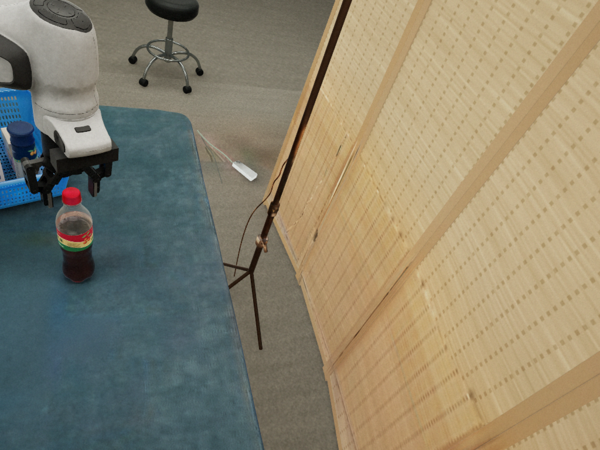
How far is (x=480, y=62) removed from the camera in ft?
3.442

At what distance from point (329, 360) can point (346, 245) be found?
492 mm

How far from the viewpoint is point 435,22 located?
119.6cm

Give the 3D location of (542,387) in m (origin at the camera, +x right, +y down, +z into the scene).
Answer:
(0.452, 0.301, 0.821)

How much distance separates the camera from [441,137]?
1.175 metres

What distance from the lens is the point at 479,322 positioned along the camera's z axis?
996mm

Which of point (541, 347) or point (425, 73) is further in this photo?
point (425, 73)

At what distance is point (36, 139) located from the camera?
116.7cm

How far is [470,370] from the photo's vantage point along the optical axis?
1005 mm

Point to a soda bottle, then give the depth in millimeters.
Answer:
[83, 268], 907 millimeters

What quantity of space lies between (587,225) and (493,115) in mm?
358

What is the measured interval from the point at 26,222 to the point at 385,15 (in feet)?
3.868

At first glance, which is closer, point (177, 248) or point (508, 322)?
point (508, 322)

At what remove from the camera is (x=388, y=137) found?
4.608 ft

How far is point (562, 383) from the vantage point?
2.564ft

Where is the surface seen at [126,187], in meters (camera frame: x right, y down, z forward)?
(-0.455, -0.099, 1.158)

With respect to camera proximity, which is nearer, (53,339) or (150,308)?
(53,339)

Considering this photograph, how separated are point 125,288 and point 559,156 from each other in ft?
3.030
